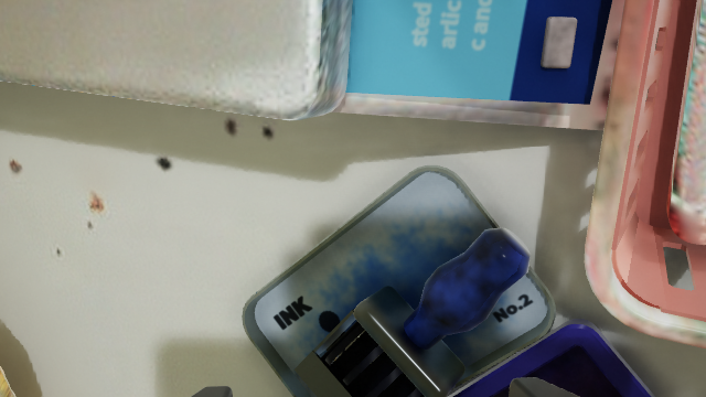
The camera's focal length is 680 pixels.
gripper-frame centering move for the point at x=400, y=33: right 12 mm, up 61 mm
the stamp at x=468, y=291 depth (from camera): 204 mm
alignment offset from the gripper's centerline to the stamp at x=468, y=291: right 38 mm, down 13 mm
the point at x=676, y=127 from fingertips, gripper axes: right 97 mm, up 36 mm, forward 92 mm
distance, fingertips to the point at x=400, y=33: 89 mm
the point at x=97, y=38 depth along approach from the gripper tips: 69 mm
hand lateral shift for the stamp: right 38 mm
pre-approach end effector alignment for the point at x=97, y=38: left 59 mm, up 60 mm
